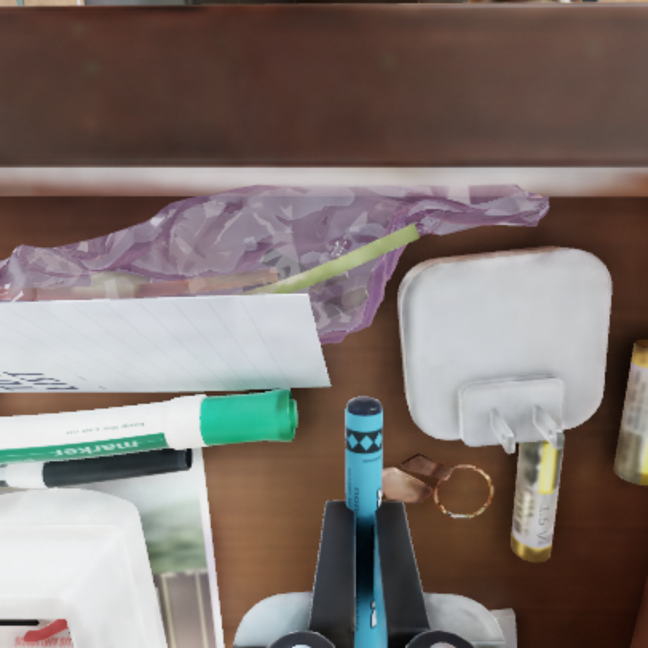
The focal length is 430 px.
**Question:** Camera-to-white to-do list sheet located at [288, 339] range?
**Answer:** The white to-do list sheet located at [288, 339] sits about 10.9cm away.

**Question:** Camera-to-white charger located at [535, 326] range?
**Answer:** The white charger located at [535, 326] sits about 12.1cm away.

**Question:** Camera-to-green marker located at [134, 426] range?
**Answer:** The green marker located at [134, 426] sits about 13.8cm away.

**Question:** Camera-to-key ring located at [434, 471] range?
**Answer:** The key ring located at [434, 471] sits about 15.3cm away.

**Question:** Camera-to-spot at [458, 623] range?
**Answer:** The spot at [458, 623] sits about 6.6cm away.

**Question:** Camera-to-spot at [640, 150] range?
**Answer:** The spot at [640, 150] sits about 5.8cm away.

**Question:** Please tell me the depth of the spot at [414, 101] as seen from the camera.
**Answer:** Its depth is about 6.0cm.

